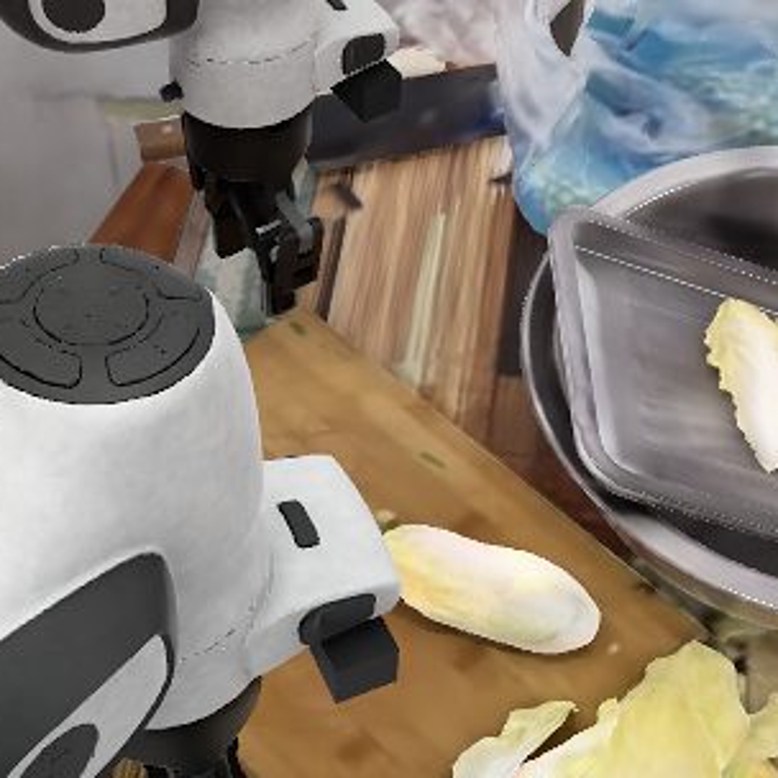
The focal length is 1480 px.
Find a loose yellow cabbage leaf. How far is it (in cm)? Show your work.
Location: (728, 717)
Edges: (650, 665), (749, 728)
Size in the image = sqrt((749 - 650)**2 + (728 - 665)**2) = 117 px
Physical size ~ 6.2 cm
Depth = focal length * physical size / size in the image = 1480 * 6.2 / 117 = 78.4 cm
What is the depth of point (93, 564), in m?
0.41
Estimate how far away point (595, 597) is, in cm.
87.9
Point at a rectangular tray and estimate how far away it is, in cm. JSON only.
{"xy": [669, 451], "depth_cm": 85.6}
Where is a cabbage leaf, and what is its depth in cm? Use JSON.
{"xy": [769, 415], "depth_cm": 87.2}
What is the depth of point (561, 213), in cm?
91.7
